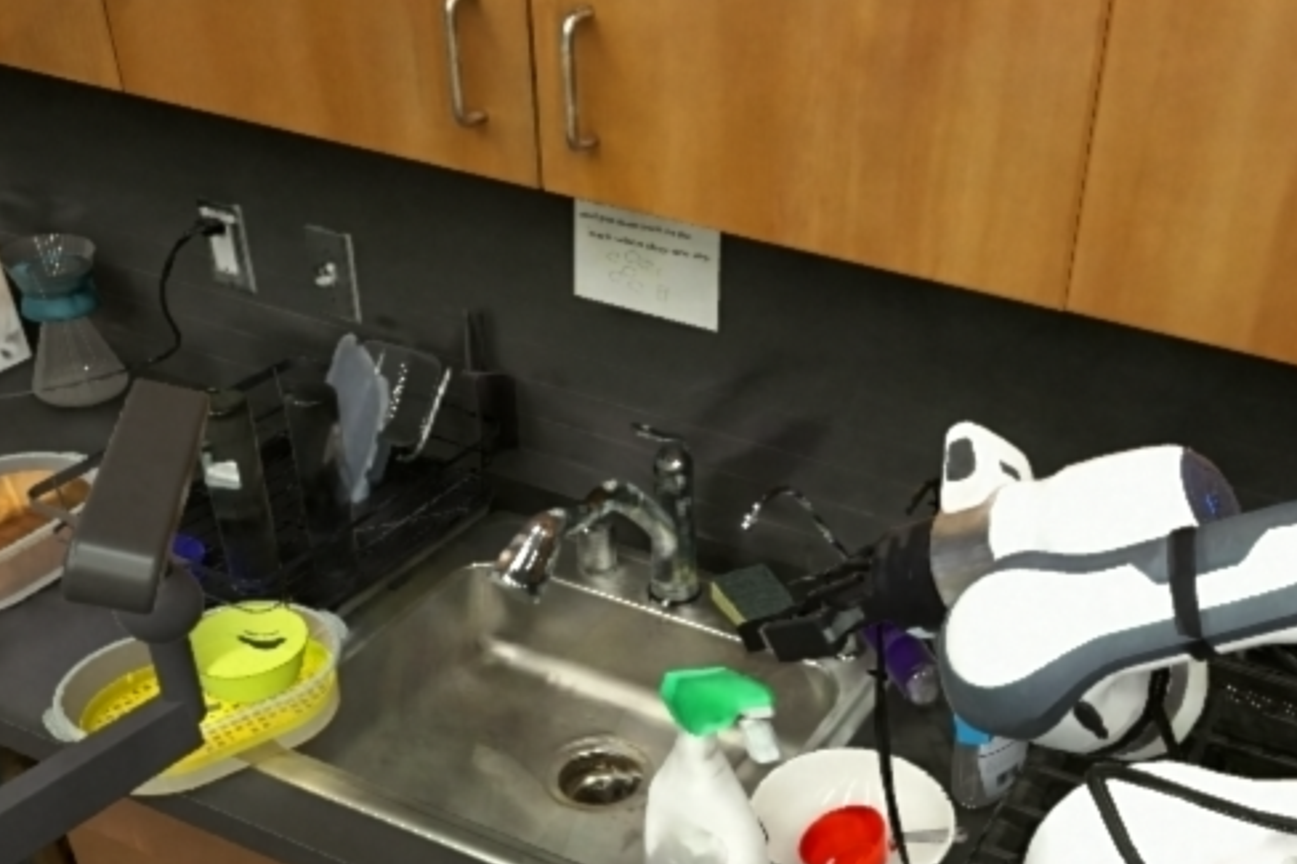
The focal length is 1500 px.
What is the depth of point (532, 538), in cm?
137.6
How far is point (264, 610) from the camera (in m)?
1.46
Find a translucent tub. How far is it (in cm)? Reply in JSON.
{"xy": [314, 708], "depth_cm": 141.4}
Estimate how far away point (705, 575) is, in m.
1.69
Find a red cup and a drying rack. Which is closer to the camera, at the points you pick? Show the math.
Red cup: at (857, 854), depth ≈ 132.2 cm
Drying rack: at (376, 498), depth ≈ 176.3 cm
Comparison: 132.2 < 176.3
Closer: red cup
